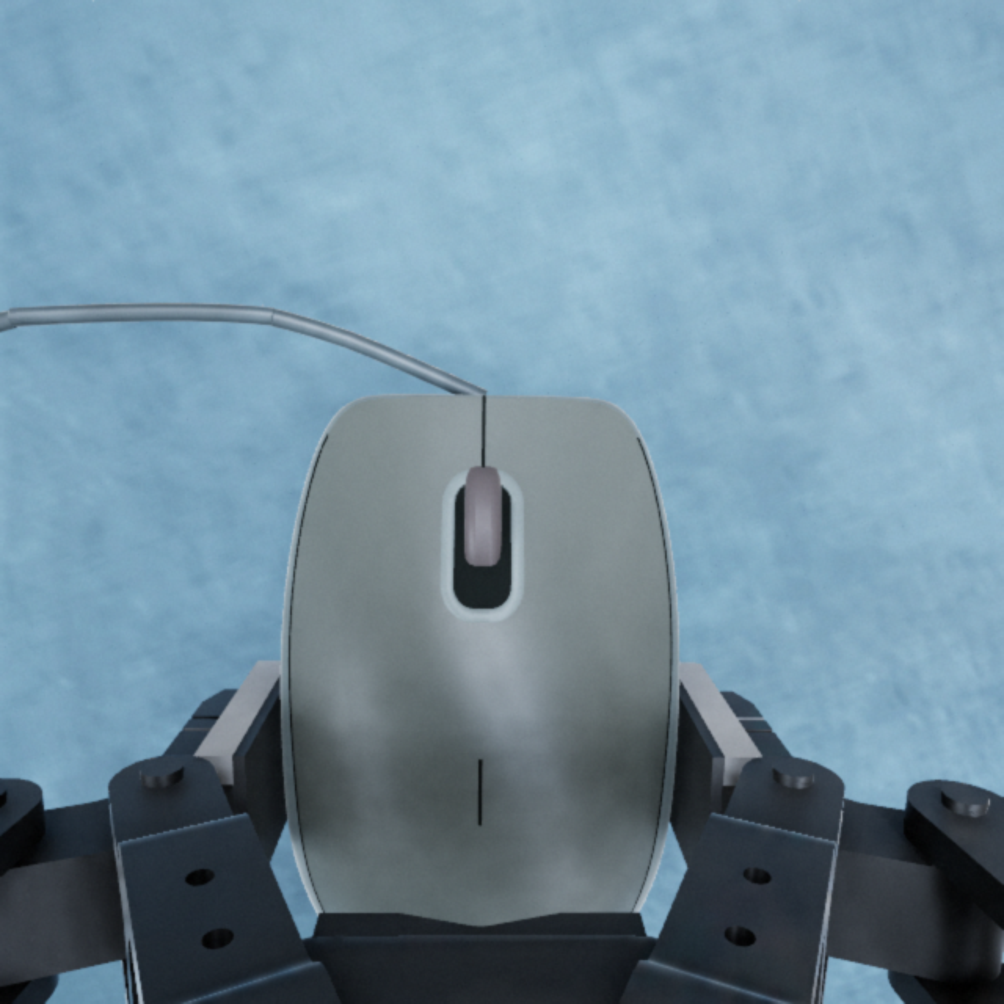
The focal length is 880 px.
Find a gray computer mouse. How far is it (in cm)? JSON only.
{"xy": [518, 733], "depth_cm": 12.0}
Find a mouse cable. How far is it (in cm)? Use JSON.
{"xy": [352, 338], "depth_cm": 13.3}
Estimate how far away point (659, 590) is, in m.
0.130
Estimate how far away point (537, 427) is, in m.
0.132
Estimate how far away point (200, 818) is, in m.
0.097
